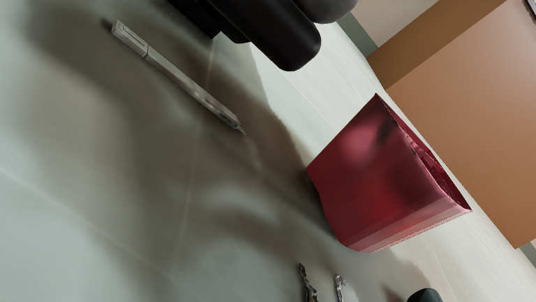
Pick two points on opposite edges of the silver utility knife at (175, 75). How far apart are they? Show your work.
Physical span: about 16.9 cm
Edges: (112, 24), (244, 131)
Apparent span = sqrt((244 - 112)^2 + (131 - 24)^2) = 170 px
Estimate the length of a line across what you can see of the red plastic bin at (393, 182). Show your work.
Physical span: about 15.8 cm
Edges: (339, 132), (413, 236)
Apparent span = sqrt((413 - 339)^2 + (236 - 132)^2) = 128 px
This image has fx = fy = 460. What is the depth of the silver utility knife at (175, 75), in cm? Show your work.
Depth = focal length * physical span / apparent span = 460 * 16.9 / 170 = 45.7 cm
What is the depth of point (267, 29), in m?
0.536
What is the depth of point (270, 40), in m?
0.546
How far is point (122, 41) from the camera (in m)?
0.399
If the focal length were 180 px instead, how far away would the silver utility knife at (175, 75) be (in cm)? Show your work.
Depth = focal length * physical span / apparent span = 180 * 16.9 / 170 = 17.9 cm
